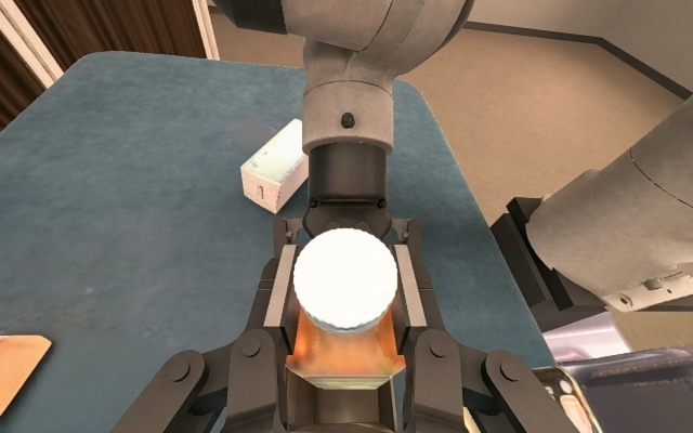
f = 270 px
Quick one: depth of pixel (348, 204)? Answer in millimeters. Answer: 244 millimeters
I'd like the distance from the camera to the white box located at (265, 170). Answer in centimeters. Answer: 33.9 centimeters
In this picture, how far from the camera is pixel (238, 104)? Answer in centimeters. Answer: 50.2 centimeters
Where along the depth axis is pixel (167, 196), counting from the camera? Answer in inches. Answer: 14.1 inches
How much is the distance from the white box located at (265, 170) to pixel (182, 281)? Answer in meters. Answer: 0.159 meters
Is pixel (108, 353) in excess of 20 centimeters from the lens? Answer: Yes
